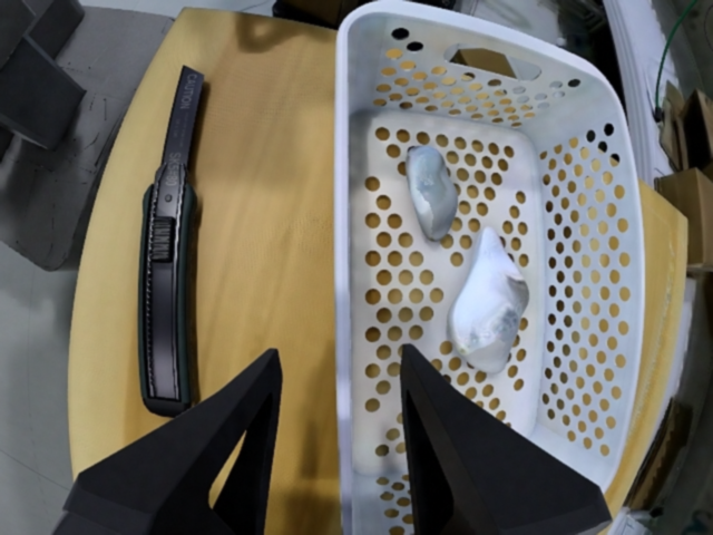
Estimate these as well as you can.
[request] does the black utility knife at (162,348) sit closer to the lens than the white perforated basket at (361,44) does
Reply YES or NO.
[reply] NO
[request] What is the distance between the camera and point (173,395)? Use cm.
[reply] 17.5 cm
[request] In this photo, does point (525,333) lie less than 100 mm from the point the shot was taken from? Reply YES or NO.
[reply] NO
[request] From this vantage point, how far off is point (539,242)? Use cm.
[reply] 22.7 cm
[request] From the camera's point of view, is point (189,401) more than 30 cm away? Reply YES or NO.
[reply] NO
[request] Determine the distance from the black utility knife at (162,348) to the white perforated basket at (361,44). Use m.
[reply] 0.200 m
